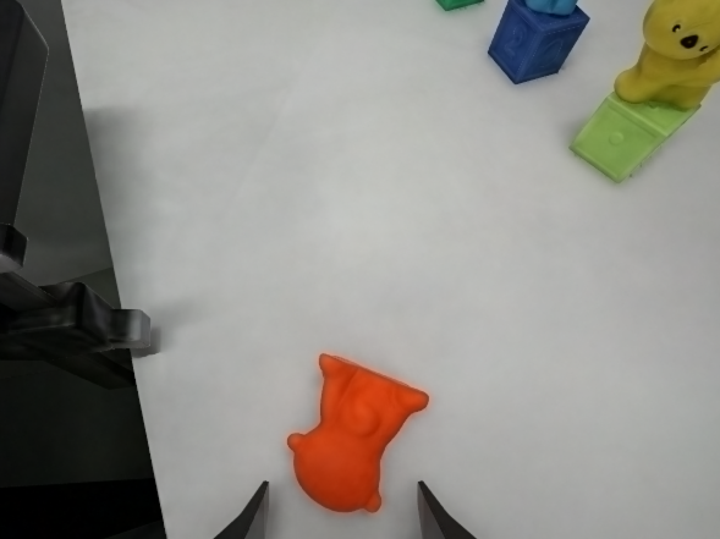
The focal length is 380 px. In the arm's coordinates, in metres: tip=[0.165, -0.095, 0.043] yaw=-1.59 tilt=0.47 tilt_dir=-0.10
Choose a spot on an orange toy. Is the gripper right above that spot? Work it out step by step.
Orange toy: at (322, 465)
Spot straight below the gripper: (342, 491)
Error right in the image ≈ -0.011 m
Error up in the image ≈ 0.013 m
Image right, in the arm's axes = (cos(yaw), sin(yaw)) = (cos(-1.59), sin(-1.59)) = (-0.019, -1.000)
Image up, in the arm's axes = (-sin(yaw), cos(yaw)) = (1.000, -0.019)
Move = error right · image right + error up · image up = -0.011 · (-0.019, -1.000) + 0.013 · (1.000, -0.019) = (0.013, 0.011) m
New position = tip + move = (0.165, -0.095) + (0.013, 0.011) = (0.178, -0.084) m
Distance to move = √(0.013² + 0.011²) = 0.017 m
Lined up (within 0.02 m)? 0.017 < 0.02, so yes
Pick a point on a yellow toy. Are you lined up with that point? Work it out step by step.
Yellow toy: at (676, 76)
Spot straight below the gripper: (342, 491)
Error right in the image ≈ 0.237 m
Error up in the image ≈ 0.264 m
Image right, in the arm's axes = (cos(yaw), sin(yaw)) = (cos(-1.59), sin(-1.59)) = (-0.019, -1.000)
Image up, in the arm's axes = (-sin(yaw), cos(yaw)) = (1.000, -0.019)
Move = error right · image right + error up · image up = 0.237 · (-0.019, -1.000) + 0.264 · (1.000, -0.019) = (0.259, -0.242) m
New position = tip + move = (0.165, -0.095) + (0.259, -0.242) = (0.424, -0.337) m
Distance to move = √(0.259² + (-0.242)²) = 0.354 m
Lined up (within 0.02 m)? 0.354 ≥ 0.02, so no
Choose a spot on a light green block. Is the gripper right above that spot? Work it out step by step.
Light green block: at (627, 136)
Spot straight below the gripper: (342, 491)
Error right in the image ≈ 0.229 m
Error up in the image ≈ 0.251 m
Image right, in the arm's axes = (cos(yaw), sin(yaw)) = (cos(-1.59), sin(-1.59)) = (-0.019, -1.000)
Image up, in the arm's axes = (-sin(yaw), cos(yaw)) = (1.000, -0.019)
Move = error right · image right + error up · image up = 0.229 · (-0.019, -1.000) + 0.251 · (1.000, -0.019) = (0.247, -0.234) m
New position = tip + move = (0.165, -0.095) + (0.247, -0.234) = (0.412, -0.329) m
Distance to move = √(0.247² + (-0.234)²) = 0.340 m
Lined up (within 0.02 m)? 0.340 ≥ 0.02, so no
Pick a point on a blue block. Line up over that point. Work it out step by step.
Blue block: at (543, 49)
Spot straight below the gripper: (342, 491)
Error right in the image ≈ 0.189 m
Error up in the image ≈ 0.364 m
Image right, in the arm's axes = (cos(yaw), sin(yaw)) = (cos(-1.59), sin(-1.59)) = (-0.019, -1.000)
Image up, in the arm's axes = (-sin(yaw), cos(yaw)) = (1.000, -0.019)
Move = error right · image right + error up · image up = 0.189 · (-0.019, -1.000) + 0.364 · (1.000, -0.019) = (0.360, -0.196) m
New position = tip + move = (0.165, -0.095) + (0.360, -0.196) = (0.525, -0.291) m
Distance to move = √(0.360² + (-0.196)²) = 0.410 m
Lined up already (within 0.02 m)? 0.410 ≥ 0.02, so no
